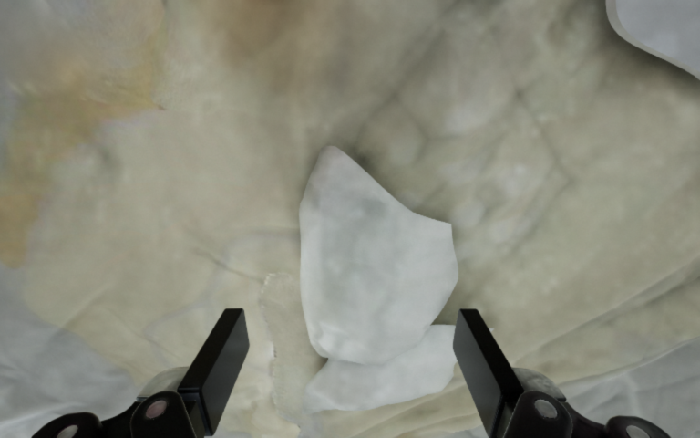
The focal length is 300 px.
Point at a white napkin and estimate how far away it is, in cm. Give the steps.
Pixel: (375, 315)
Edges: (299, 280), (458, 278)
Apparent span = √((458 − 299)² + (280 − 278)²) = 159 px
True span ≈ 8.4 cm
Distance from the camera = focal length × true span / apparent span = 300 × 8.4 / 159 = 15.8 cm
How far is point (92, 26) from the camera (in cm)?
12.5
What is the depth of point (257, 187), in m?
0.142
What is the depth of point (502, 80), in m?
0.134
